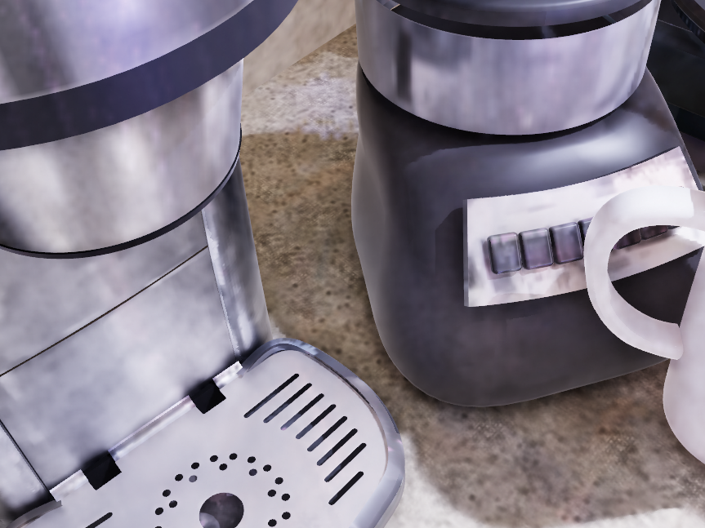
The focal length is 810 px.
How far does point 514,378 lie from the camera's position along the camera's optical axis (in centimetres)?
35.6

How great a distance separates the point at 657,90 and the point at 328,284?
0.184m

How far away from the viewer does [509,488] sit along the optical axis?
0.348 metres

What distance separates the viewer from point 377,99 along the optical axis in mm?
366

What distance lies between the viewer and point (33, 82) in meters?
0.117

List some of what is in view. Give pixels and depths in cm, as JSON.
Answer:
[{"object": "blender", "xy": [617, 65], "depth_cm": 32.9}, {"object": "coffee maker drip tray", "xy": [197, 434], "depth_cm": 34.9}]

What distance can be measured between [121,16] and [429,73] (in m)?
0.226

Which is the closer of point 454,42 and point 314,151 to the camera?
point 454,42

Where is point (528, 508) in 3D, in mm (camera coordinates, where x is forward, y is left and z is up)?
(342, -74, -103)

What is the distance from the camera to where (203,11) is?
0.125m

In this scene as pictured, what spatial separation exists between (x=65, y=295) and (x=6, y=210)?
133mm

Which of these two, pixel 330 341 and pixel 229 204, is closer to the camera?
pixel 229 204

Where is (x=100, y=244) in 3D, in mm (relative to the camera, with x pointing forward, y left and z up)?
(161, 50, 4)

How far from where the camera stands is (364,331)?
0.407 meters

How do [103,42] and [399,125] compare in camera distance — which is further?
[399,125]

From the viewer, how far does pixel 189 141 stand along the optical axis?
0.153 m

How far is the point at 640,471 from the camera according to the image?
0.351 metres
